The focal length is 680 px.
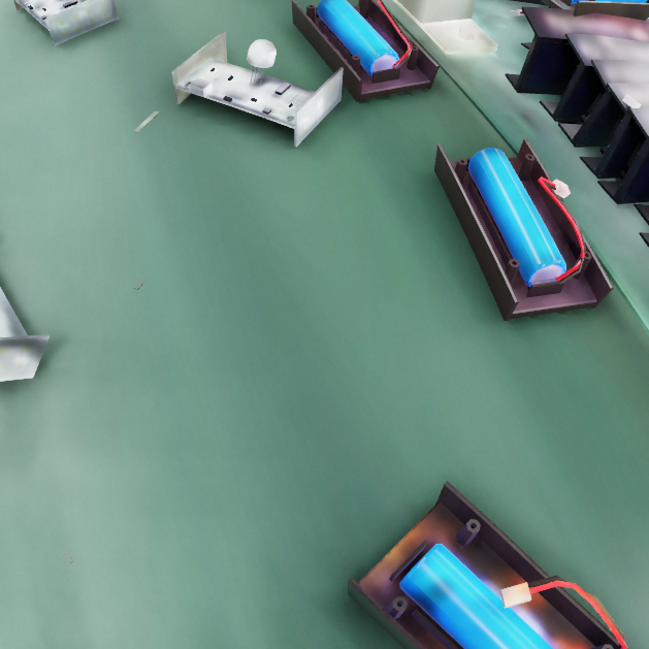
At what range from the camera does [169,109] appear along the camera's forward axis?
1.067ft

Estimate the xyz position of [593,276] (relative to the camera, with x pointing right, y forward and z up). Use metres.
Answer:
(0.109, 0.263, 0.022)

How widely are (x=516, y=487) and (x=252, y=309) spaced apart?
117 millimetres

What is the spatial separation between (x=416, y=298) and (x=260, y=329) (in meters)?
0.06

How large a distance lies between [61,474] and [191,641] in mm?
73

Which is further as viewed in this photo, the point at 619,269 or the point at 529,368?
the point at 619,269

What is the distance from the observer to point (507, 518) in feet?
0.71

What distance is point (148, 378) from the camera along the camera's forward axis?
238 mm

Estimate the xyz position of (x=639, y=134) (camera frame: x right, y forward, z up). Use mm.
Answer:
(148, 294, 93)

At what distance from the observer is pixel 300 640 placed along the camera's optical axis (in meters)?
0.19

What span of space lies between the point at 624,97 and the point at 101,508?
0.27m

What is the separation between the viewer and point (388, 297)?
26.4 centimetres

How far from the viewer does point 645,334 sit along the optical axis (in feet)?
0.86

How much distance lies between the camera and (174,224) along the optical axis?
0.28 m

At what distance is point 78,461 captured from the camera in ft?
0.72
